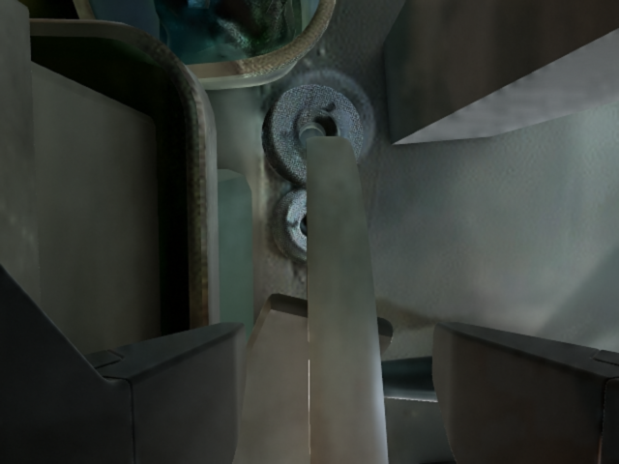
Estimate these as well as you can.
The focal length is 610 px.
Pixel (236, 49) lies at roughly 73.4 centimetres from the camera.
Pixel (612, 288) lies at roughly 87.2 centimetres from the camera.
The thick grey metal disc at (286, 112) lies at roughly 78.2 centimetres from the camera.
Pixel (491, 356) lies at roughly 7.7 centimetres from the camera.
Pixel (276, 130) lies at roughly 78.4 centimetres from the camera.
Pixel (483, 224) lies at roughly 86.1 centimetres from the camera.
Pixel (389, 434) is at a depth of 88.2 centimetres.
